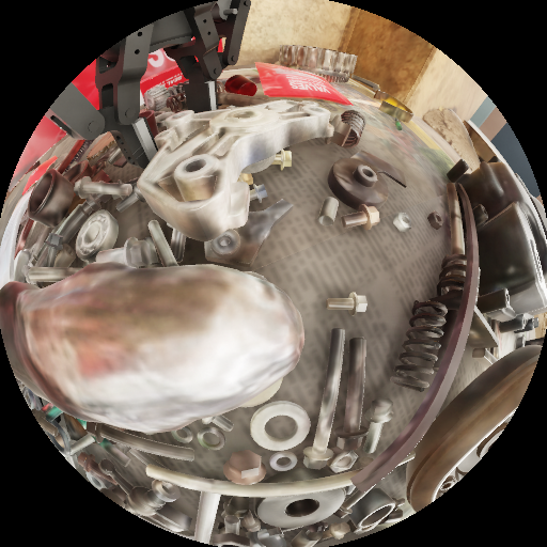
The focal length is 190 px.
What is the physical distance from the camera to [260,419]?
0.183ft

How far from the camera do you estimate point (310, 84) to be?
13.2 cm

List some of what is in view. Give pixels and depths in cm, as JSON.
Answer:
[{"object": "small bolt", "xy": [349, 305], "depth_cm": 6.9}, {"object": "silver metal casting", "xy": [197, 168], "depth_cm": 4.9}, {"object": "large dark collar", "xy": [65, 211], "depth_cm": 6.8}, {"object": "long thin cream rod", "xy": [334, 481], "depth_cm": 3.8}, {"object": "chain guide roller", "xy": [343, 181], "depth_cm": 8.8}]

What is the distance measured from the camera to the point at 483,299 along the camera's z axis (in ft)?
0.245

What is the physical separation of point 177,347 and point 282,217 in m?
0.069

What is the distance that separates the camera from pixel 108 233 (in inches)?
2.66

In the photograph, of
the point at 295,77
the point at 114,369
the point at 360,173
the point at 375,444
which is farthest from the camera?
the point at 295,77

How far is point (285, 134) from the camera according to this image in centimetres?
6.6

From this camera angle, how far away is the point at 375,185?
90 millimetres

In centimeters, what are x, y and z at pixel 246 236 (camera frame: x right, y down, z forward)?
(-1.1, -1.5, 7.6)

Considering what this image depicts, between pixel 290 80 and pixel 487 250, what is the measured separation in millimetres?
238

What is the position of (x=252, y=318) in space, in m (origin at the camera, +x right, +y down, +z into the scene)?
(-0.004, 0.010, 0.040)

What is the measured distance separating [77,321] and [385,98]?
1.268 feet

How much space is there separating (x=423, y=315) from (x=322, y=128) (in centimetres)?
10.1

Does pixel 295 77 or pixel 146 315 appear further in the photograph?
pixel 295 77

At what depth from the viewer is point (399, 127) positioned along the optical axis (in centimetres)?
14.1

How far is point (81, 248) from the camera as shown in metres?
0.064

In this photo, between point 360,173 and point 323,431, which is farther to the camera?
point 360,173
